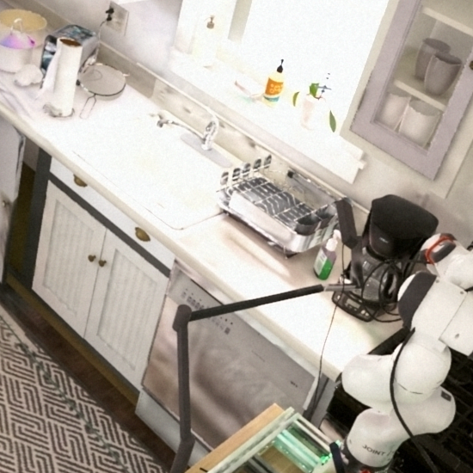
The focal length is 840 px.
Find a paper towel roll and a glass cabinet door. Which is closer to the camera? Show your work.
Paper towel roll: at (63, 76), depth ≈ 316.2 cm
Glass cabinet door: at (447, 32), depth ≈ 223.0 cm
Comparison: 223.0 < 316.2
Closer: glass cabinet door
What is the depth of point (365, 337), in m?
2.538
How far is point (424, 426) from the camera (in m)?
1.849
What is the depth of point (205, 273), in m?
2.654
